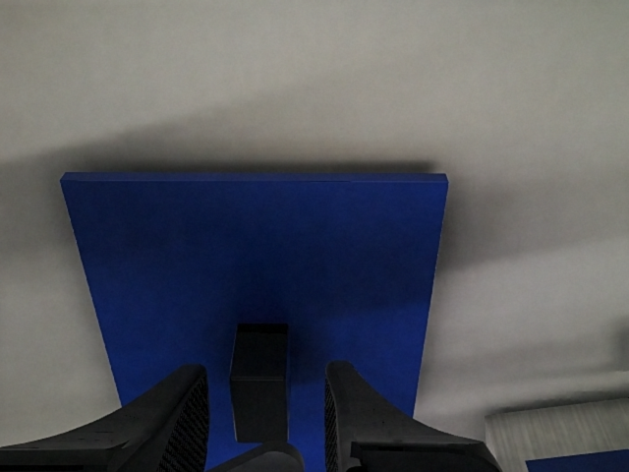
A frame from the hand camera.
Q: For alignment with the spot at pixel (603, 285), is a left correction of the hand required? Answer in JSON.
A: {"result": false}
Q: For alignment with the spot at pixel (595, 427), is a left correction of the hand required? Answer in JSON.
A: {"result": false}
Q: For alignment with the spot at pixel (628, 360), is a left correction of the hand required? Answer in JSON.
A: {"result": false}
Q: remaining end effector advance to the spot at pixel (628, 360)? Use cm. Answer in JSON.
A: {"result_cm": 2.6}
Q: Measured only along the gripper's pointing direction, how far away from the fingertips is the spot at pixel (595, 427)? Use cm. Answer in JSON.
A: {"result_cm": 2.4}
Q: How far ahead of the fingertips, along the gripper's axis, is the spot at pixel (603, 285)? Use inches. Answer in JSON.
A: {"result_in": 0.6}
